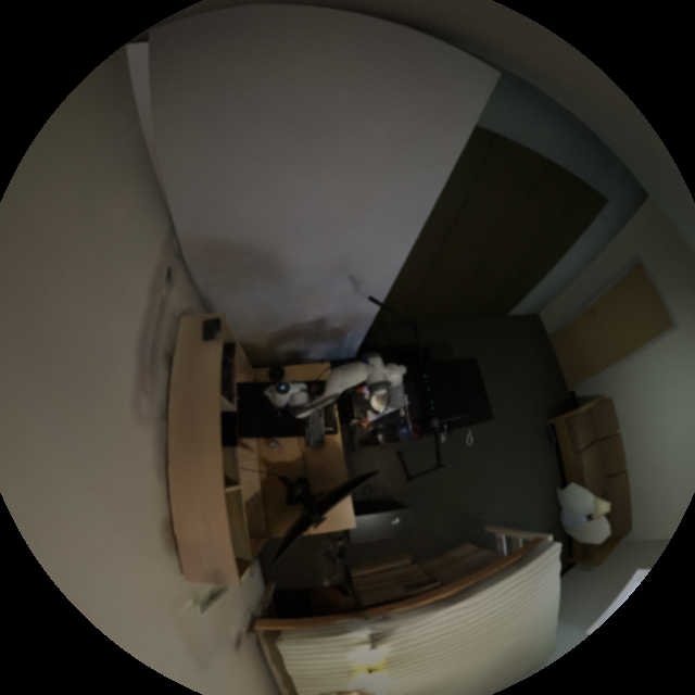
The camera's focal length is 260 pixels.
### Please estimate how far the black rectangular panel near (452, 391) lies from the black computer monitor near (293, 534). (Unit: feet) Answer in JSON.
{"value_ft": 4.8}

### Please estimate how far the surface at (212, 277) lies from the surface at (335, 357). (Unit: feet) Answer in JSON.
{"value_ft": 5.4}

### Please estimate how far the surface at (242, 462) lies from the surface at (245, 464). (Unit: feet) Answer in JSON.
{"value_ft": 0.1}

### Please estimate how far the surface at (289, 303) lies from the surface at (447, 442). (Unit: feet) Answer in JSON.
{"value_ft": 7.0}

